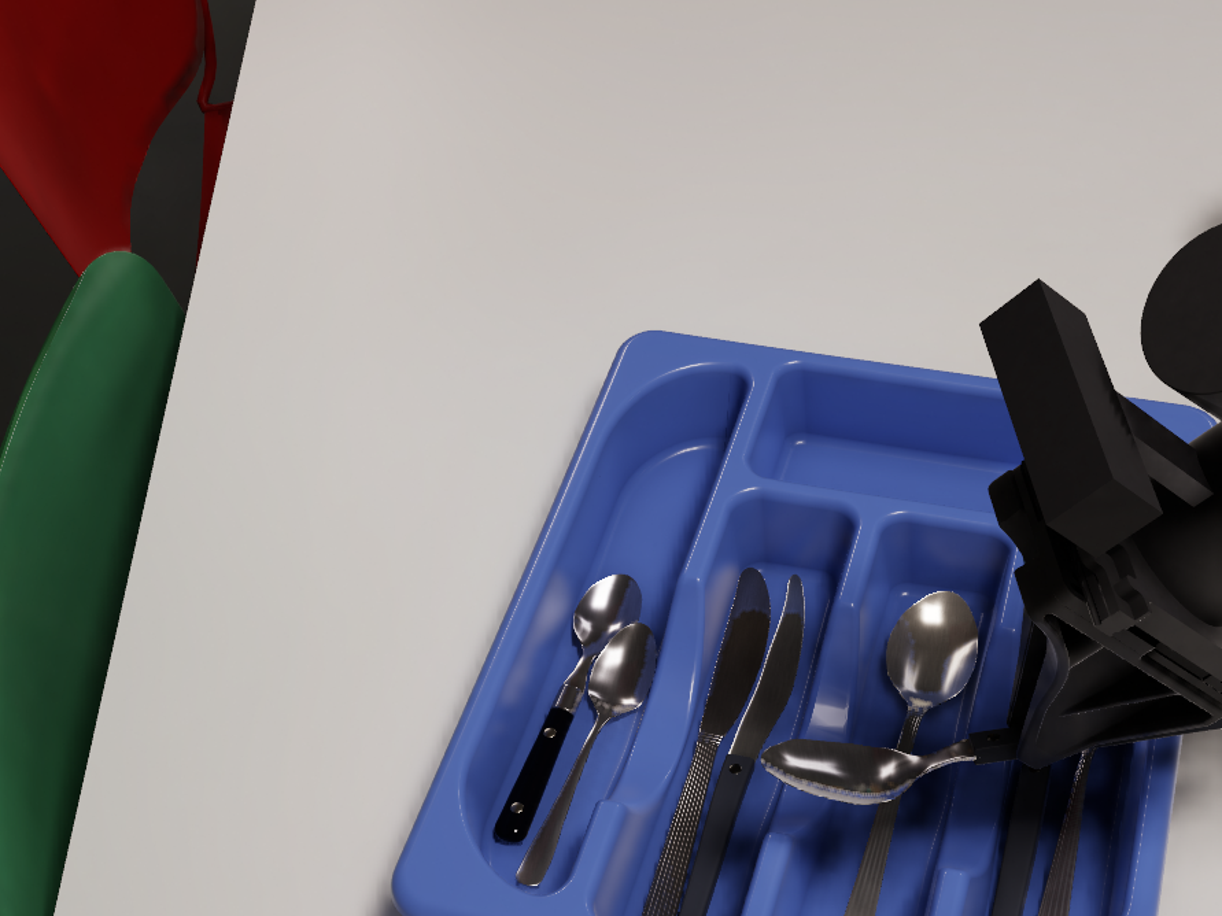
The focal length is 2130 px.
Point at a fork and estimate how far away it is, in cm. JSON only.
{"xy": [1015, 859], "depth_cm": 84.4}
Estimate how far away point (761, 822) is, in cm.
87.9
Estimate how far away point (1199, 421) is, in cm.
95.6
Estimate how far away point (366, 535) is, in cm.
102.3
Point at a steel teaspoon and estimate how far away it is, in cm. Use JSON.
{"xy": [621, 679], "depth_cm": 93.6}
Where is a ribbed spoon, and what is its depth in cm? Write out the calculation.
Position in the image: (940, 660)
Endpoints: (887, 672), (972, 672)
Apparent size = 972 - 887 = 85 px
True size ≈ 3.6 cm
Distance = focal length × true size / apparent size = 2130 × 3.6 / 85 = 90.2 cm
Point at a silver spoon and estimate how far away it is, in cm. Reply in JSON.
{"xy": [892, 774], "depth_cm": 80.3}
